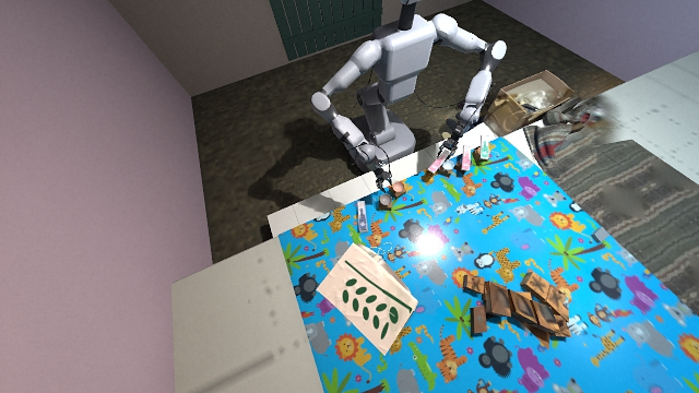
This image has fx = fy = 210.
Determine whether the white bag near (x=392, y=300) is narrower than 70 cm. Return a boolean. True
